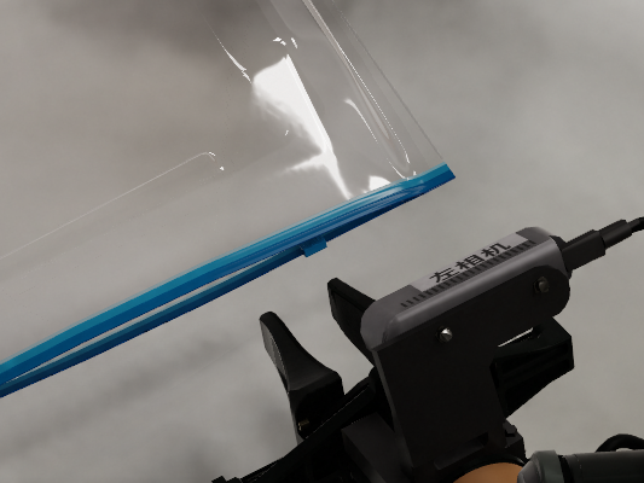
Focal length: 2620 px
**6 feet — is the point at column 367, row 237 closer than that to the camera?**
yes

**Check whether the distance from the camera to the point at column 479, row 158 is below 2.3 feet.**
no

**Estimate depth: the point at column 486, row 220.**
approx. 4 feet

**Depth of the point at column 105, row 422 from the viewer?**
approx. 4 feet

